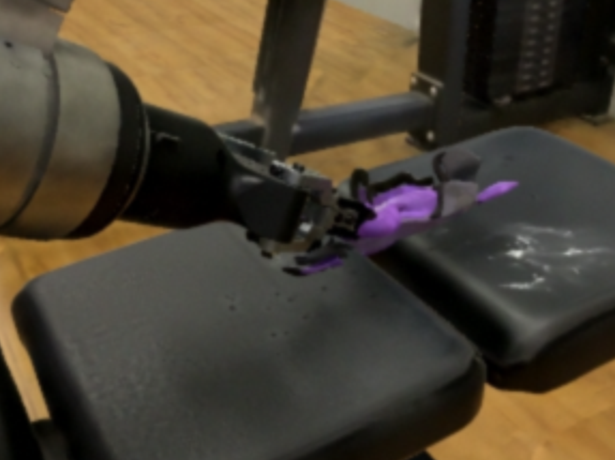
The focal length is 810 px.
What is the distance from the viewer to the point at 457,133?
169.2 centimetres

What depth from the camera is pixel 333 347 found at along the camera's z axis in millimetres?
442

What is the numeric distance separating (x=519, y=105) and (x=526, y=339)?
1380mm

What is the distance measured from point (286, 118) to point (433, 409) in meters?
1.122

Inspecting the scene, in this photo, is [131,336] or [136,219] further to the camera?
[131,336]

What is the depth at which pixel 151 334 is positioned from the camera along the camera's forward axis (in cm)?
46.3

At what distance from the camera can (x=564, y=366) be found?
0.463 metres

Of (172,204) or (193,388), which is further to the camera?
(193,388)

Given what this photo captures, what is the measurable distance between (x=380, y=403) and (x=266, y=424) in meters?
0.058

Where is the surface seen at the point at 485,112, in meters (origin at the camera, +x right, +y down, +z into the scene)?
(0.379, -0.251, 1.706)

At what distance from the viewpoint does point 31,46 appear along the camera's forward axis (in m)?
0.265

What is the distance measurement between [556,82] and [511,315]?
1.419m

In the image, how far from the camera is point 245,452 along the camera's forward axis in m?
0.384

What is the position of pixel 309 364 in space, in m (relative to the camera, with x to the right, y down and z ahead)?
(0.001, 0.072, 0.433)

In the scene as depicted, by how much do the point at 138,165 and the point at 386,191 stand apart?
23.0cm

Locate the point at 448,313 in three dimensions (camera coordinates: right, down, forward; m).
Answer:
(0.088, 0.052, 0.498)

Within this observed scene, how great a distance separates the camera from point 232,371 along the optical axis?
1.416 ft

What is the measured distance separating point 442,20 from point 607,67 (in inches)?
19.70

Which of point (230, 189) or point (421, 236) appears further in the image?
point (421, 236)

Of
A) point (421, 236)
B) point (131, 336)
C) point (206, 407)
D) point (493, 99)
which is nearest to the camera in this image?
point (206, 407)

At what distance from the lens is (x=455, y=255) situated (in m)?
0.515

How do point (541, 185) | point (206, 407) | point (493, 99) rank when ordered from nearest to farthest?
point (206, 407)
point (541, 185)
point (493, 99)

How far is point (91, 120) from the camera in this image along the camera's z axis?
27.2 centimetres
